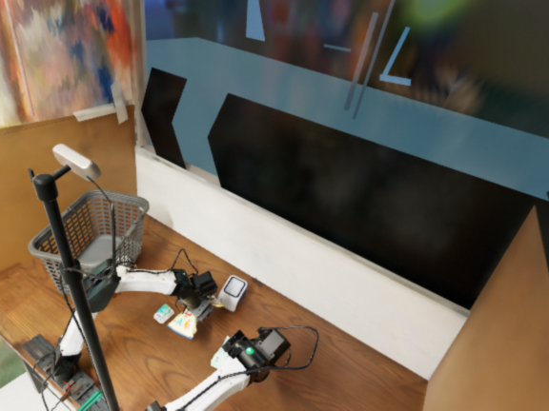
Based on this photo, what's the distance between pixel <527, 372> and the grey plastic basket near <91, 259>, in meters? Around 1.512 metres.
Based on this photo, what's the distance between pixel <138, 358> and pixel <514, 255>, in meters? Around 1.221 metres.
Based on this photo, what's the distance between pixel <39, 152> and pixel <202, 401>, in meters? Around 1.134 metres.
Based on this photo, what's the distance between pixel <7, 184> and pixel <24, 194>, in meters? Around 0.080 metres.
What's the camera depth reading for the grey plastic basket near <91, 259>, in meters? Around 1.425 metres.
